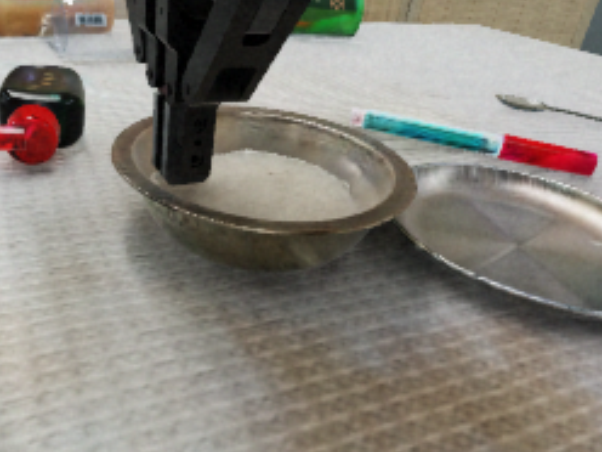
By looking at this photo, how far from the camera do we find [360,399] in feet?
0.585

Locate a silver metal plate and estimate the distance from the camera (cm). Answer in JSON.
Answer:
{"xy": [593, 266], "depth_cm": 28.2}

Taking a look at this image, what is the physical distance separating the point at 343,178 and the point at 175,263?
0.105 m

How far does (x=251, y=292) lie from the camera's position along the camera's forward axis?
214 mm

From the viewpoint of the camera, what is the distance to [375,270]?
0.245 metres

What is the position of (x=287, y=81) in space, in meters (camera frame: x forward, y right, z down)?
(0.498, -0.017, -0.136)

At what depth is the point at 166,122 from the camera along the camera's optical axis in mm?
214

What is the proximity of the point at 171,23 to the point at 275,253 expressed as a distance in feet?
0.307

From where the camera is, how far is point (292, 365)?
0.185m

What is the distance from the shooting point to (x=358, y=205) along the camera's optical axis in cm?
25.9

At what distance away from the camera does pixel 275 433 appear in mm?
160

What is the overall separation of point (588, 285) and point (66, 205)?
0.798 feet

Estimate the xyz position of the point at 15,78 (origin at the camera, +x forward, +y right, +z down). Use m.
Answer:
(0.289, -0.171, -0.088)

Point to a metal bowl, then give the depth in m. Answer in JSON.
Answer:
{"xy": [268, 249], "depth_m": 0.203}

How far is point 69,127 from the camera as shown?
0.947ft
